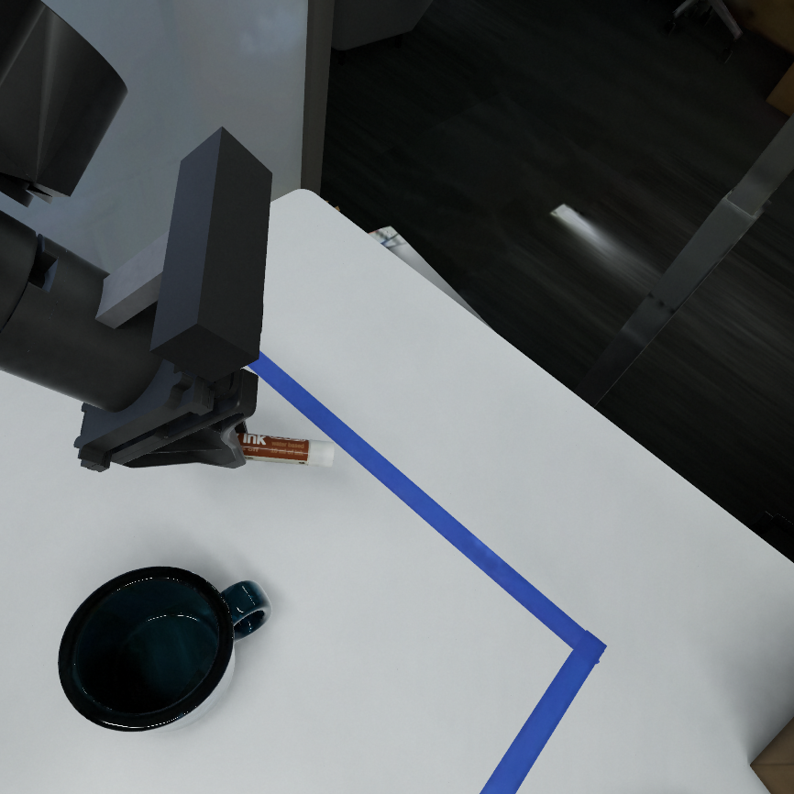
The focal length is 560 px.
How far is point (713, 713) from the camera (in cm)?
52.1
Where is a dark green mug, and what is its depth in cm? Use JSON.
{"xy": [171, 672], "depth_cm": 42.7}
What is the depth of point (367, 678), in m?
0.469
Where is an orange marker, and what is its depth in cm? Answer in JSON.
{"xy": [321, 449], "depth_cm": 36.5}
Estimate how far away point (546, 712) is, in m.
0.488
